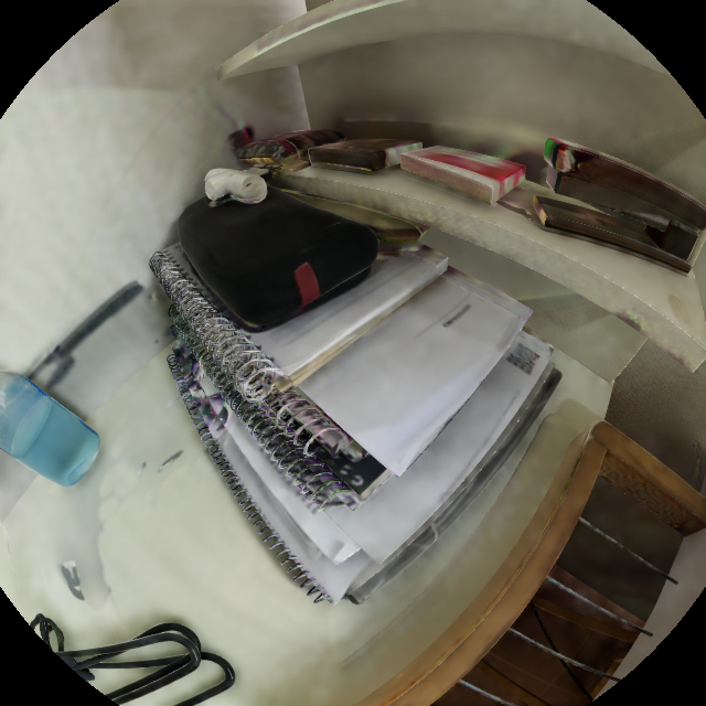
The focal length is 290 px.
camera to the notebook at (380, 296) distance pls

0.163 meters

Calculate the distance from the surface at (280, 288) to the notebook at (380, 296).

0.058 meters

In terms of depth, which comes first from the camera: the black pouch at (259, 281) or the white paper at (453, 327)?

the black pouch

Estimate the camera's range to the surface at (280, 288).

0.134 meters

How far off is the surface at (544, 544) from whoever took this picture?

0.113 meters

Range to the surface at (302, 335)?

0.149 meters

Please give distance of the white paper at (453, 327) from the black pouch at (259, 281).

0.108 meters

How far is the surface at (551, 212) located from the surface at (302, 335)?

0.146 meters

